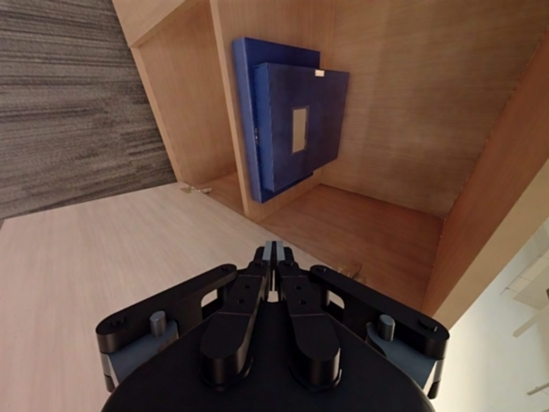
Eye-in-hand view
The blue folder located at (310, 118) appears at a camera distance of 43.1 centimetres.
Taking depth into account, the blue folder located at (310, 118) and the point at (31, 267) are 61.7 centimetres apart.
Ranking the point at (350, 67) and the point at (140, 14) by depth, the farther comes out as the point at (350, 67).
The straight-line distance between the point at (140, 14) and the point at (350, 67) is 52.1 centimetres.
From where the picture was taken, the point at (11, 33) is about 42.3 centimetres away.
